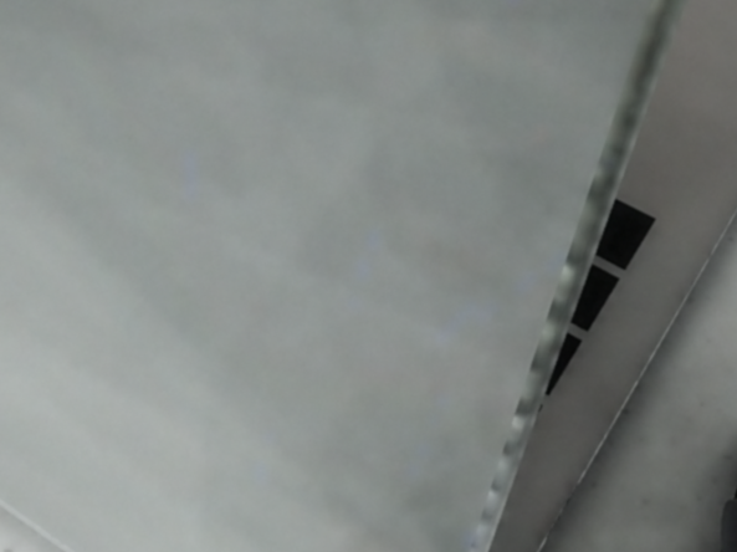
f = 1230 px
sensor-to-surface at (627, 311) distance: 29.1 centimeters
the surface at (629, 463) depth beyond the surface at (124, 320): 11.7 centimeters
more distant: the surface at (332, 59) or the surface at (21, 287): The surface at (21, 287)
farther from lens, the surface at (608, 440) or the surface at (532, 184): The surface at (608, 440)
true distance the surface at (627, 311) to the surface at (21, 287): 15.3 centimeters
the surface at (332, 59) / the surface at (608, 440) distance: 20.1 centimeters
